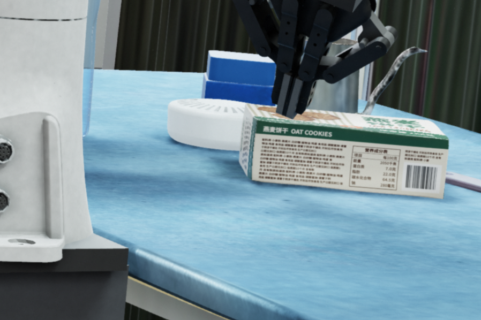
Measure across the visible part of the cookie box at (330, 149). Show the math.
Physical size ≈ 16.1 cm
Edge pixels: (240, 141), (447, 160)
Size in the image = sqrt((447 - 240)^2 + (160 - 141)^2) = 208 px
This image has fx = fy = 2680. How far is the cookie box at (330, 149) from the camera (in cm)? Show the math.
Distance from the camera = focal length * physical size / size in the image = 2680 * 16.1 / 208 = 207.4 cm
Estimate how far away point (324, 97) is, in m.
2.376
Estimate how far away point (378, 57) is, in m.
1.907
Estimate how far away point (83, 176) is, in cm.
166.9
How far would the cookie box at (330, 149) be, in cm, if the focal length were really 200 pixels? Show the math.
Distance from the camera = focal length * physical size / size in the image = 200 * 16.1 / 208 = 15.5 cm
